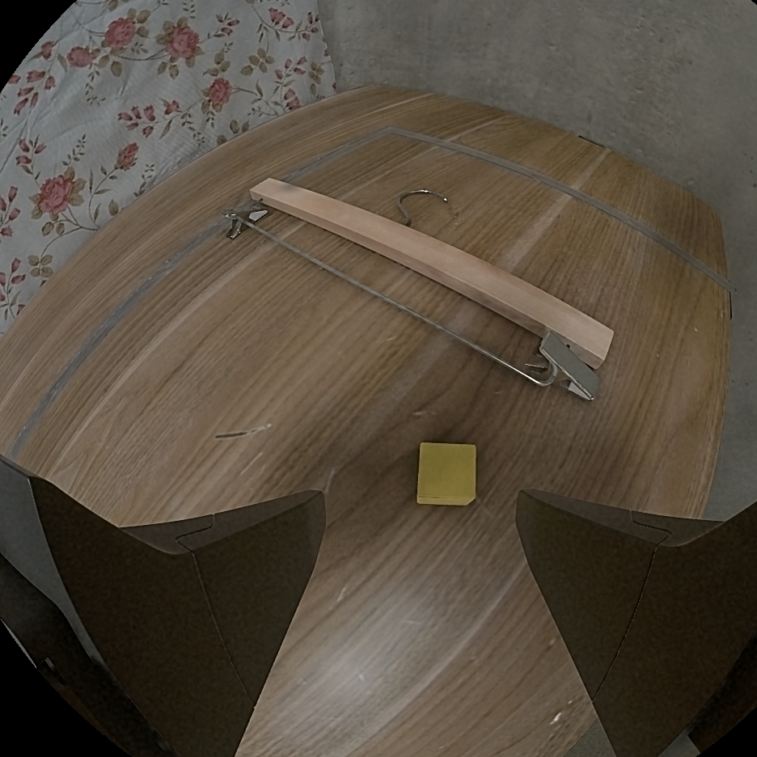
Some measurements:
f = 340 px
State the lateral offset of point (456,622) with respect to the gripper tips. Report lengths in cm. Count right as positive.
1.8
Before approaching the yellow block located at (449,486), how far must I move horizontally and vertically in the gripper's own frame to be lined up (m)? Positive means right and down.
0.013, 0.015
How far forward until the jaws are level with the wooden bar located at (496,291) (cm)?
12.8
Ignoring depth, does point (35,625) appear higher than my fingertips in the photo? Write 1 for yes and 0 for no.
0
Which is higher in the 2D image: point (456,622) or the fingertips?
the fingertips
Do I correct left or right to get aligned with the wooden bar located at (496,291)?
right
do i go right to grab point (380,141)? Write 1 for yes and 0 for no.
0
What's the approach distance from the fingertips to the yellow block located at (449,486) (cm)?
5.7
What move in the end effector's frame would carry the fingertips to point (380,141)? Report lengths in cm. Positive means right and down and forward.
-4.5, -32.1, 29.0
